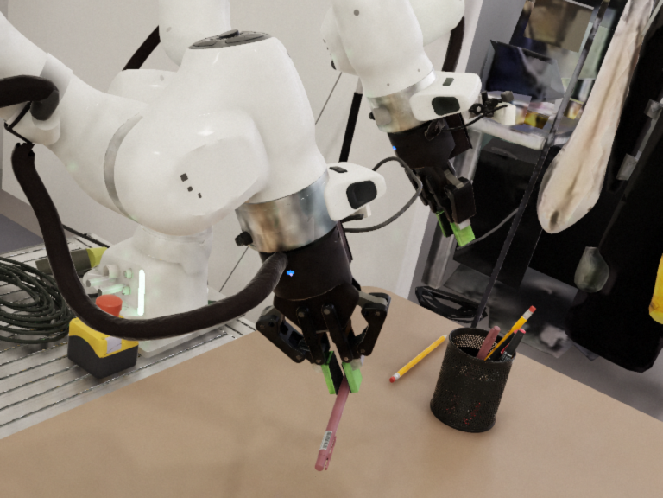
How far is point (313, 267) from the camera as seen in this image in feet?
2.29

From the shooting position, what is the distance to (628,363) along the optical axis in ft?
7.33

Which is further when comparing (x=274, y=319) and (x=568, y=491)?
(x=568, y=491)

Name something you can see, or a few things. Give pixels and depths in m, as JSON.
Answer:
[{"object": "yellow pencil", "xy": [403, 370], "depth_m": 1.064}, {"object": "black mesh pen holder", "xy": [452, 357], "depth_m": 0.957}, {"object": "dusky pink pen", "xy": [340, 406], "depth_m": 0.762}]

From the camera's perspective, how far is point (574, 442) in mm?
995

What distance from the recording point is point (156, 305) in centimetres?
127.5

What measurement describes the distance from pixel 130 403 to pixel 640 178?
5.364 feet

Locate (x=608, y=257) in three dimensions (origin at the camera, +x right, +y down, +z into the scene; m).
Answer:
(0.754, 0.022, 2.192)

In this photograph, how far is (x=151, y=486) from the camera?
781 mm

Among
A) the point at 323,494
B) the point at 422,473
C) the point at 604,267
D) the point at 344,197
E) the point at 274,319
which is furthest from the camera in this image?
the point at 604,267

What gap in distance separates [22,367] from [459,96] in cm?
71.9

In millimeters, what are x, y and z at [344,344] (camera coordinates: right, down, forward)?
(13, 90, 756)

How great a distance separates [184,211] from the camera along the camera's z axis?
0.59 metres

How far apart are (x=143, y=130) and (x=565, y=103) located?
1897 millimetres

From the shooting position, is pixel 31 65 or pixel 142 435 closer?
pixel 31 65

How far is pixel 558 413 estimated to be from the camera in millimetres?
1050

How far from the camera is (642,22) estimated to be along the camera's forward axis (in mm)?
1970

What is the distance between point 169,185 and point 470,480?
50.3cm
